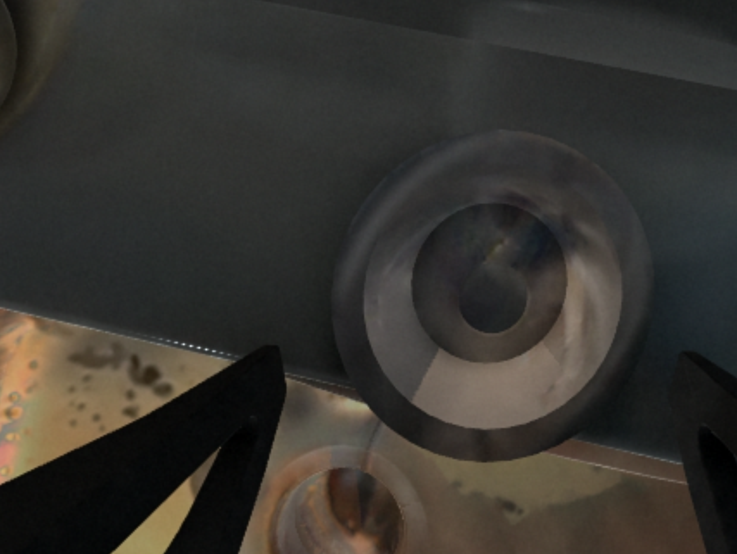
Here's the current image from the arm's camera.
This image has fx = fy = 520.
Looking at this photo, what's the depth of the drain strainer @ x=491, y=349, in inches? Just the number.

5.0

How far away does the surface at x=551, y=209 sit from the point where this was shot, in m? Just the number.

0.112

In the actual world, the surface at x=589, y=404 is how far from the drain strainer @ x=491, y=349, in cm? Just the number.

3.2

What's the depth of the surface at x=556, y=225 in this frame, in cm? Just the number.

11.6

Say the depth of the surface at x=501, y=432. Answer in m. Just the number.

0.104

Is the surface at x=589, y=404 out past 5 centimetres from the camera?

Yep

